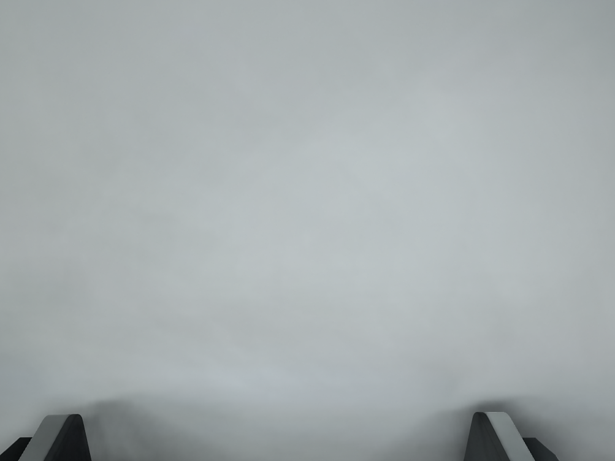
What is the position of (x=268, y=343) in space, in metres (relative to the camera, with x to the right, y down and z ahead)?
(-0.008, 0.024, 0.102)

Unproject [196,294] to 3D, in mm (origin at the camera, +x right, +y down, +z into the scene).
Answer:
(-23, 13, 96)

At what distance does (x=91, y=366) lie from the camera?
10.5 centimetres

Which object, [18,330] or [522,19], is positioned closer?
[522,19]

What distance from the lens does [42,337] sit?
0.329ft

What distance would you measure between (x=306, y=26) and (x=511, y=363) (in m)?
0.08

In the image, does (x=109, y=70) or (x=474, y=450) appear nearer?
(x=109, y=70)

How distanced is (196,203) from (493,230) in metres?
0.06

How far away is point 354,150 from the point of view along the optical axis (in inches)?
3.24

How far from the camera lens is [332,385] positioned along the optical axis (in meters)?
0.11

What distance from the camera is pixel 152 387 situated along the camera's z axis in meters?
0.11

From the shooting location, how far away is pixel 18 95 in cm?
7.6

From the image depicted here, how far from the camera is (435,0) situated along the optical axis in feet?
0.23

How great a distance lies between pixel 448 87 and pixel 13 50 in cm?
6.9

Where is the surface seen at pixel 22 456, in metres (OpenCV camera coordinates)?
(-0.054, 0.043, 0.087)

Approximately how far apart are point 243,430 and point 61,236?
6.3cm

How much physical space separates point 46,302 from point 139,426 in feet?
0.13

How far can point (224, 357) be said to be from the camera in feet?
0.34

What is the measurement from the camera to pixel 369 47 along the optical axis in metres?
0.07

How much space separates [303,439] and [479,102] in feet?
0.29

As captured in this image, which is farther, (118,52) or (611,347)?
(611,347)
